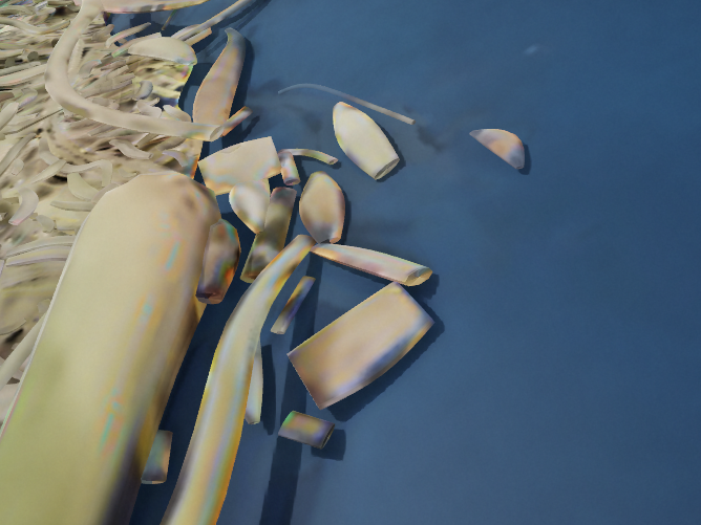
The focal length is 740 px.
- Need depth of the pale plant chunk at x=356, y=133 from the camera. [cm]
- ~19.7 centimetres.
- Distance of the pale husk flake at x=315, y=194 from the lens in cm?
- ~18.7 centimetres.
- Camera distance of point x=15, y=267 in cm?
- ~22.1 centimetres.
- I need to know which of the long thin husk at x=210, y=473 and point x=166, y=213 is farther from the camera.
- Point x=166, y=213.
